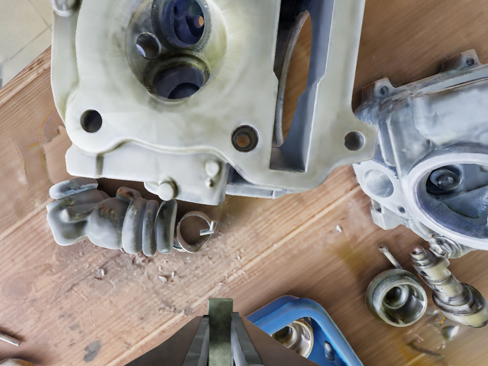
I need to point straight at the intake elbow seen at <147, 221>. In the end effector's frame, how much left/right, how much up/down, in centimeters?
The sideways and vertical offset from the gripper's axis to the intake elbow seen at <147, 221> is 4.7 cm left and 2.7 cm up.
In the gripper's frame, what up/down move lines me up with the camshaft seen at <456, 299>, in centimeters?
In the end effector's frame, the vertical correction needed to align with the camshaft seen at <456, 299> is 4.0 cm down.
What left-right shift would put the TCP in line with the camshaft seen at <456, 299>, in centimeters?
Taken left-right from the claw, the camshaft seen at <456, 299> is located 18.7 cm right.
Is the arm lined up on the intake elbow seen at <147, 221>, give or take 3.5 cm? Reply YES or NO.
NO
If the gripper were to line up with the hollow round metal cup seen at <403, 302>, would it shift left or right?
To line up with the hollow round metal cup seen at <403, 302>, the gripper must shift right.
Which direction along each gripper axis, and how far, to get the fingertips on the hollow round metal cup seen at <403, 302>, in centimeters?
In the end effector's frame, the offset from the fingertips to the hollow round metal cup seen at <403, 302> is 16.1 cm right, 5.2 cm down and 11.0 cm forward.
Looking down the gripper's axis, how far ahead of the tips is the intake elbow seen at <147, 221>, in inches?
Only counting the approach direction, the intake elbow seen at <147, 221> is forward of the fingertip plane by 2.4 in.
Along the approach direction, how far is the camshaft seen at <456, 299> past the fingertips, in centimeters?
Measured along the approach axis, the fingertips are short of the camshaft seen at <456, 299> by 9.2 cm.
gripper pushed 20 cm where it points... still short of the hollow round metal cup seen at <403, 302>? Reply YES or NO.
NO
